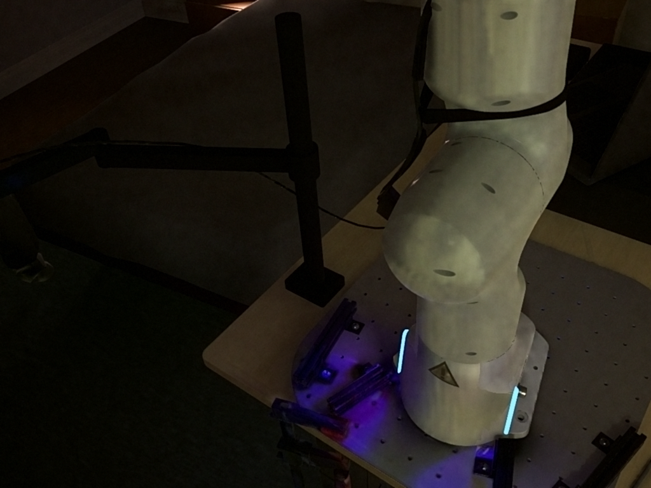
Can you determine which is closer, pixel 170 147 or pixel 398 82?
pixel 170 147

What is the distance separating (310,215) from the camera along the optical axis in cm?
84.4

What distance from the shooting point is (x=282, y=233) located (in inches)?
67.32

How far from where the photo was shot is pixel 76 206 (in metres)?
1.953

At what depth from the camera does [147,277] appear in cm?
206.1

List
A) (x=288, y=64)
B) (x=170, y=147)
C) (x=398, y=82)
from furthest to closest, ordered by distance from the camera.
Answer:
(x=398, y=82)
(x=170, y=147)
(x=288, y=64)

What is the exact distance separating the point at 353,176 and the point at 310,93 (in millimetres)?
504

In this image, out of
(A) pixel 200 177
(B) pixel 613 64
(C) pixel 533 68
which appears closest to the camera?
(C) pixel 533 68

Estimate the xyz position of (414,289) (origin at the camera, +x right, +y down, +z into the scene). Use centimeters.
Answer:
(7.3, 3.8, 51.2)

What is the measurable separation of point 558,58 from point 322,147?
1.608m

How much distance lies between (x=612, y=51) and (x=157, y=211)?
4.110 ft

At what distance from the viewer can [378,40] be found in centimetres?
259.0

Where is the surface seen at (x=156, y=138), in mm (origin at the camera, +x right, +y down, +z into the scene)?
(-577, -359, 2110)

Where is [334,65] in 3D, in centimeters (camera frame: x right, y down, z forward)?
(3.4, -70.9, 245.6)

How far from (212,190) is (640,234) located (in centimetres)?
124.6

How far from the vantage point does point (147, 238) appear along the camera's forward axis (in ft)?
6.172

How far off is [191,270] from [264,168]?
1.130 meters

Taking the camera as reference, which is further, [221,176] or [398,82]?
[398,82]

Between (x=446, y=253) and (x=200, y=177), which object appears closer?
(x=446, y=253)

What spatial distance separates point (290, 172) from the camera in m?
0.796

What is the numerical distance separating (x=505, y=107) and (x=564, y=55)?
54mm

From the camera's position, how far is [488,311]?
1.941 feet

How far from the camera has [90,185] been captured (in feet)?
6.357
